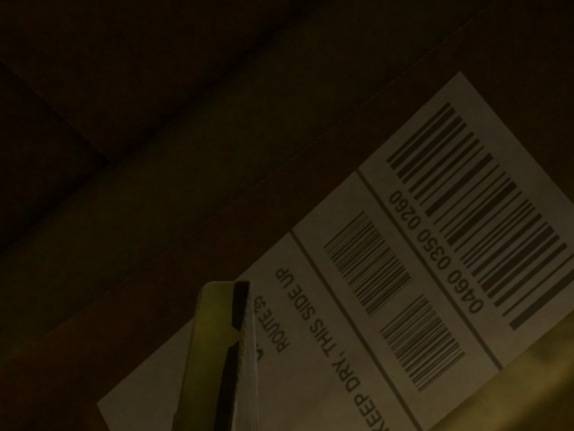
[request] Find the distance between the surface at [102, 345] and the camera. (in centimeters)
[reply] 37.0
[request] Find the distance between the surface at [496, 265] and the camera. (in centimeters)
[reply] 29.5
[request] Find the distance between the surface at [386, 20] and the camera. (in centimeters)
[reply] 39.9
